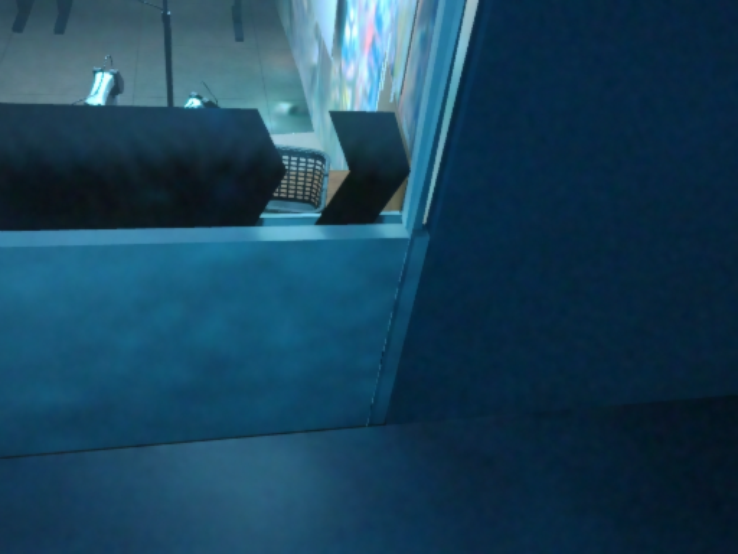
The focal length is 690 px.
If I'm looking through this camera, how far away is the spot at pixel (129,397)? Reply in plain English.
About 2.67 m.

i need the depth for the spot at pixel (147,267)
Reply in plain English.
2.25 m from the camera.

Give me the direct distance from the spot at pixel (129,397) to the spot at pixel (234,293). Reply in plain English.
0.67 m or so.

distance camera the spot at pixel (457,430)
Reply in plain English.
Roughly 3.16 m from the viewpoint.

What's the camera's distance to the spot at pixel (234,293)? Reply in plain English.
2.40 m, roughly.

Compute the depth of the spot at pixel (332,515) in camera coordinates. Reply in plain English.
I'd estimate 2.77 m.

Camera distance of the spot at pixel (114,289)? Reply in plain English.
2.29 m, roughly.

